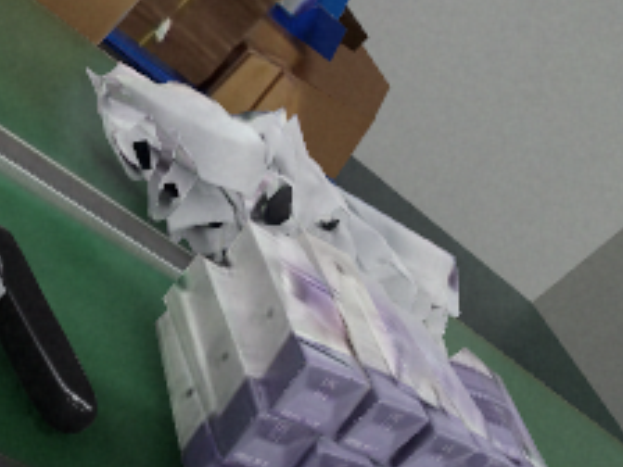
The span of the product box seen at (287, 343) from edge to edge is 2.5 in.
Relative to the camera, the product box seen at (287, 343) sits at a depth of 25.8 in.
